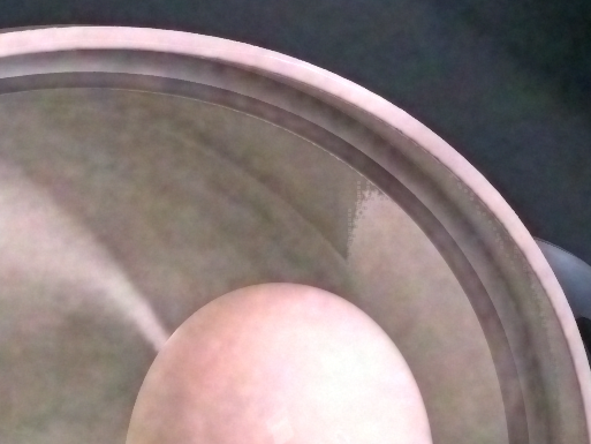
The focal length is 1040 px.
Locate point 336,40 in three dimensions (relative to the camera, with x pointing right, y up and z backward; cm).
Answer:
(0.6, 2.7, -16.3)

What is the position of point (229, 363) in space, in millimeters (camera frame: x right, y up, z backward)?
(-7, -15, -107)

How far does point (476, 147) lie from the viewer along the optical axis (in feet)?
0.579

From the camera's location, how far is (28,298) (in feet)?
0.483

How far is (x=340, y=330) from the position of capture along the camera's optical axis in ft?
0.364

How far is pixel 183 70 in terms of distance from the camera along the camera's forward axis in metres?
0.101

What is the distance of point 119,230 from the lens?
0.495 ft

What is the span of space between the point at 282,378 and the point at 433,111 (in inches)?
3.07

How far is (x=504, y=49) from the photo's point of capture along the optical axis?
0.575 ft

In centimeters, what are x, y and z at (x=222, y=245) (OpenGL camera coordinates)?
(-1.1, -0.4, -15.8)

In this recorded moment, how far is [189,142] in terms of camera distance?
0.148 m

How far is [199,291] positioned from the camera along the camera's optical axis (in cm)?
15.8

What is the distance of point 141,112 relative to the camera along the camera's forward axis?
14.3 cm
